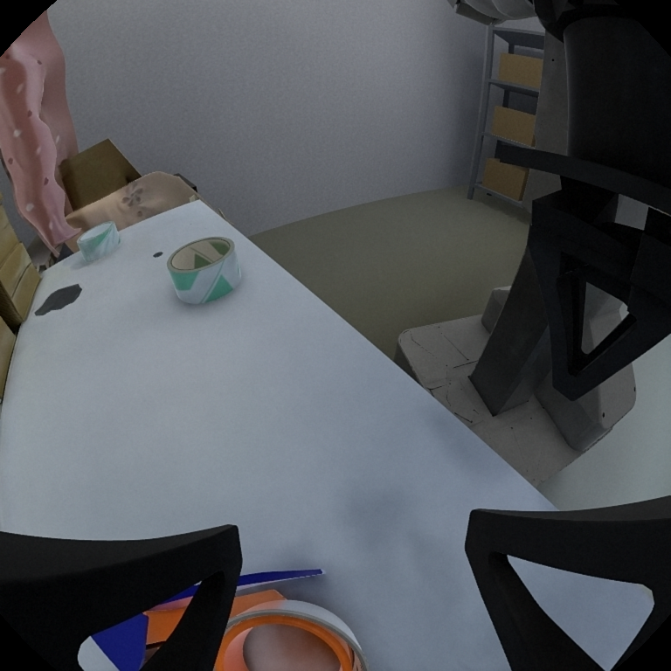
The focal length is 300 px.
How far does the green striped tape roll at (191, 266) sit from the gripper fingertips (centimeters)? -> I'd put it at 40.4 cm.
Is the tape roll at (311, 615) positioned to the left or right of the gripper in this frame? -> Left for the tape roll at (311, 615).
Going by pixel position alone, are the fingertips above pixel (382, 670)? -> Yes.
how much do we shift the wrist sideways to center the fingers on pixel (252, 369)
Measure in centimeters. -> Around 8.3 cm left.
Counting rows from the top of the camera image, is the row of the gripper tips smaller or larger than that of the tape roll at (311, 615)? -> The row number is smaller for the gripper tips.
